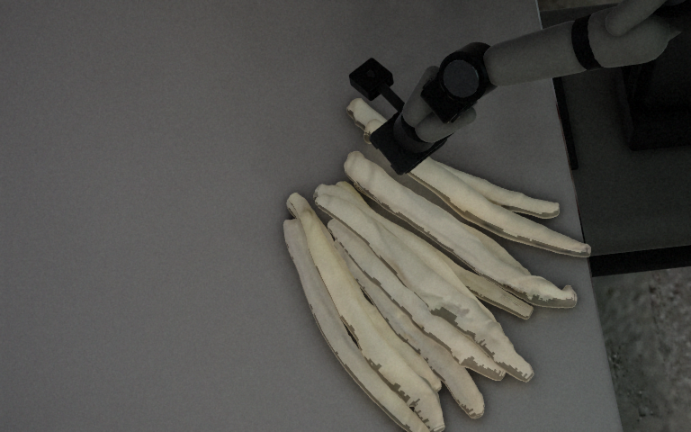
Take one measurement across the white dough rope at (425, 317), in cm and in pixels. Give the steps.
Real span ≈ 29.2 cm
Endpoints: (327, 227), (493, 379)
Apparent span = sqrt((493 - 327)^2 + (379 - 227)^2) = 225 px
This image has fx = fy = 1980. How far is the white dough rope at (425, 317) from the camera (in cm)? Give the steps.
Distance = focal length * real span / apparent span = 1980 * 29.2 / 225 = 257.0 cm
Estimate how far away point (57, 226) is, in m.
2.594
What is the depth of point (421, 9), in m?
2.735
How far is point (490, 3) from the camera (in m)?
2.739
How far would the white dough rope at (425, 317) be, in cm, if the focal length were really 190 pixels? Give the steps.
Distance = focal length * real span / apparent span = 190 * 29.2 / 225 = 24.7 cm
